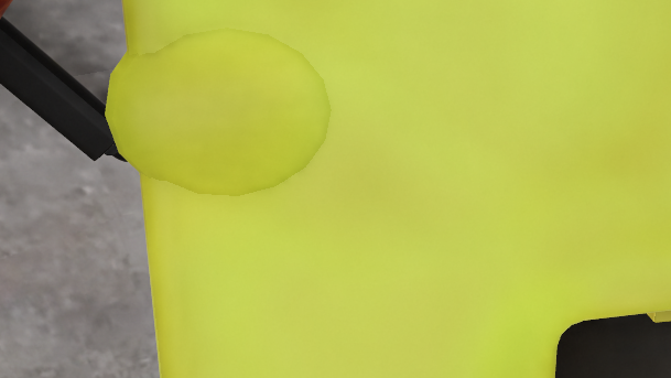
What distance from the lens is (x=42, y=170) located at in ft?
3.01

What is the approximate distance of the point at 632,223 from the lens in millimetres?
72

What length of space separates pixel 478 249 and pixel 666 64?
2.0cm

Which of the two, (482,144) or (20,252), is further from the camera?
(20,252)

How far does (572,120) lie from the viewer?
68 mm

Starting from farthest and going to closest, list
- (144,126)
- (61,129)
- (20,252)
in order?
(20,252) → (61,129) → (144,126)

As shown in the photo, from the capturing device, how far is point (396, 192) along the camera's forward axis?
0.222 feet

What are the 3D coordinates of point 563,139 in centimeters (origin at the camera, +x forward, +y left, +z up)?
(6.8, -1.7, 0.4)

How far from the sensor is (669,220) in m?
0.07

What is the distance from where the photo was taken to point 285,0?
0.06 meters

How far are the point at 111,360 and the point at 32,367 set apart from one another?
82 millimetres

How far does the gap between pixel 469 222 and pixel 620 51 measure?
1.7 cm

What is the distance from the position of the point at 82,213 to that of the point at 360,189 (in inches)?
35.32

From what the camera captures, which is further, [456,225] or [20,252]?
[20,252]

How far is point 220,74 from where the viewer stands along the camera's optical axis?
0.06m

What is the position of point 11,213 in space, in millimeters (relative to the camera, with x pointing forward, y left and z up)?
(932, 316, -23)

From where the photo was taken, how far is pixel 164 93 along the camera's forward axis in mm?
62

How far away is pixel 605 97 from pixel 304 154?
0.02m

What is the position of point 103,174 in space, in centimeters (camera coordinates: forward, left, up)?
(91.5, 22.4, 1.4)

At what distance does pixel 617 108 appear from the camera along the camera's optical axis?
0.07m

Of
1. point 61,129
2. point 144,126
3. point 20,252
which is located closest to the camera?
point 144,126
